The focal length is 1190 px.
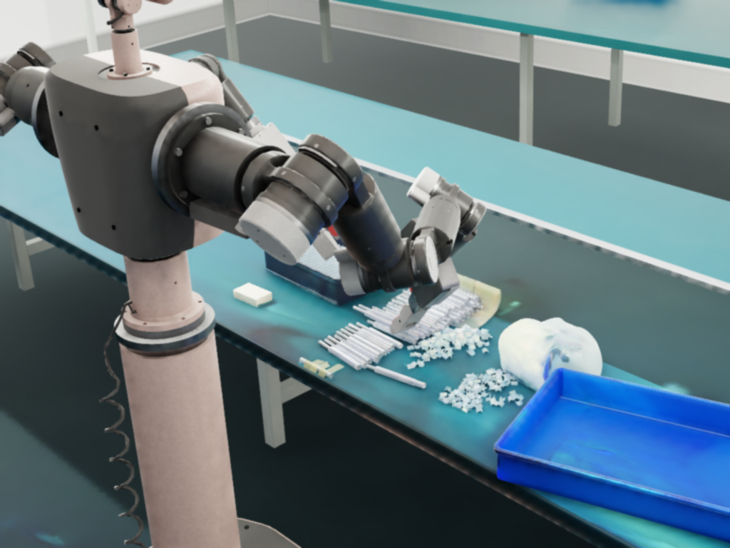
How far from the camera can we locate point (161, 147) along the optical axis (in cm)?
163.5

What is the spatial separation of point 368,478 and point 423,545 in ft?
0.993

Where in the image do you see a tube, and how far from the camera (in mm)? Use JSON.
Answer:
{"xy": [324, 372], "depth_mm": 2214}

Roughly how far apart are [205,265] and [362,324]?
47.5 centimetres

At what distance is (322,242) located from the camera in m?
2.276

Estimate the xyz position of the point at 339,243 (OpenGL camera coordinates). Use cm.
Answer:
(-5.7, 6.8, -268.0)

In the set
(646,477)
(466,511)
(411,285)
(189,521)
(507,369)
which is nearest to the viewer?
(411,285)

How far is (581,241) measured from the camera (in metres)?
2.702

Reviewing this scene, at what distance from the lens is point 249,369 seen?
3557 millimetres

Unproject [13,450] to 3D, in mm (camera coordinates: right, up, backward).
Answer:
(-953, -479, -3224)

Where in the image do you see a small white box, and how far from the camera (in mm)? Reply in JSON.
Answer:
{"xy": [257, 298], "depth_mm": 2483}

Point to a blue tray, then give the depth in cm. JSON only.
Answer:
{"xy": [677, 460], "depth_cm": 191.4}

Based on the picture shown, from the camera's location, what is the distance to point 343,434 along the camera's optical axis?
3.215 meters

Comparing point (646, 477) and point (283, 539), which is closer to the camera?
point (646, 477)

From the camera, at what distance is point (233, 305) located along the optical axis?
98.51 inches

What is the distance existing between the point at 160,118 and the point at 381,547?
4.733ft

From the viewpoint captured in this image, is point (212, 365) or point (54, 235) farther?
point (54, 235)

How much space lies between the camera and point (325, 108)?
12.122ft

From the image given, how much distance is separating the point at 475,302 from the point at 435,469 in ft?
2.572

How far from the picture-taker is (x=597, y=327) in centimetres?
235.2
